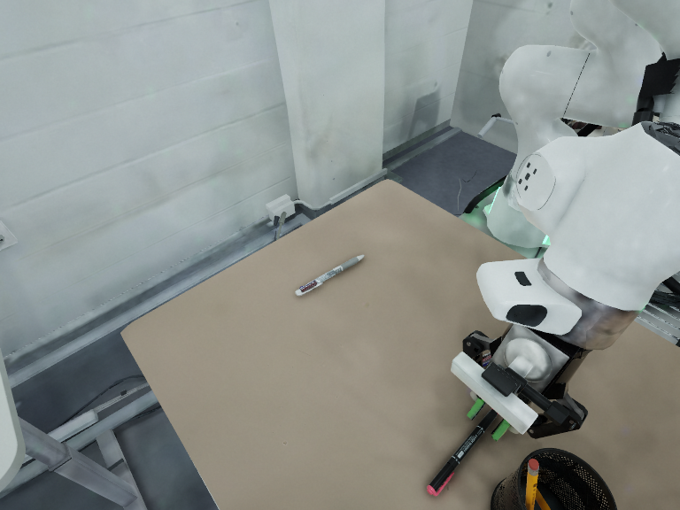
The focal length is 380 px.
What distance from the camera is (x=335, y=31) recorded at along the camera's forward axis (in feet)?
5.18

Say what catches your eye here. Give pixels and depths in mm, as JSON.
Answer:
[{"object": "yellow writing utensil", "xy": [532, 471], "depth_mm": 289}, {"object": "black highlighter pen", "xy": [459, 455], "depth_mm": 445}]

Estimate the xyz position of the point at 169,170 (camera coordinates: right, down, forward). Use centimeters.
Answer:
(-70.8, -35.1, 157.6)

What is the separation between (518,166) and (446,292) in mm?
347

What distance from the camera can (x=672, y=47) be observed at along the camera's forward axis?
368mm

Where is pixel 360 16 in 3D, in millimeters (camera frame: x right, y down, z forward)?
(89, -1021, 1624)

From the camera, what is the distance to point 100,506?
1.20 m

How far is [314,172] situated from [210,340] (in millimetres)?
1480

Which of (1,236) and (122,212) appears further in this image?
(122,212)

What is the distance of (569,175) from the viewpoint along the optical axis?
0.33m

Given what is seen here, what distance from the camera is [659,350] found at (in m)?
0.54

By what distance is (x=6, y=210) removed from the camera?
4.139 feet

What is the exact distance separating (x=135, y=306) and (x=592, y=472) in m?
1.80

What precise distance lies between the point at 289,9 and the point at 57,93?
2.759 feet

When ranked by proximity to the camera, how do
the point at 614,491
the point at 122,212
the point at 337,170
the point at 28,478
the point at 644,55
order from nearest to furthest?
1. the point at 614,491
2. the point at 644,55
3. the point at 28,478
4. the point at 122,212
5. the point at 337,170

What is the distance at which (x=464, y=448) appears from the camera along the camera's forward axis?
17.71 inches

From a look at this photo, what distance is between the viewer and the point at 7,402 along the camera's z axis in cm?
51.2

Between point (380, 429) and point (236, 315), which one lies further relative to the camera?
point (236, 315)
